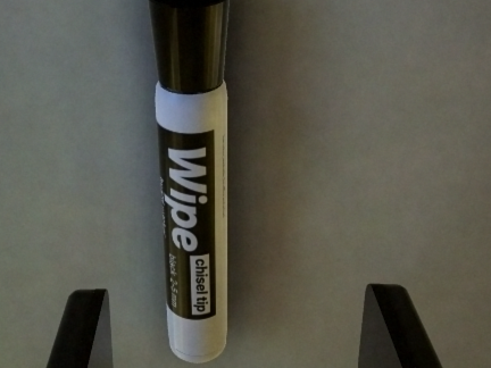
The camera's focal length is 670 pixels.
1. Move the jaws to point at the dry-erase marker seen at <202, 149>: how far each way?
Left 0.2 inches, up 0.4 inches
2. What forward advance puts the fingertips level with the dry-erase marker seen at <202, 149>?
2.3 inches
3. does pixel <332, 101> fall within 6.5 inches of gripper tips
Yes
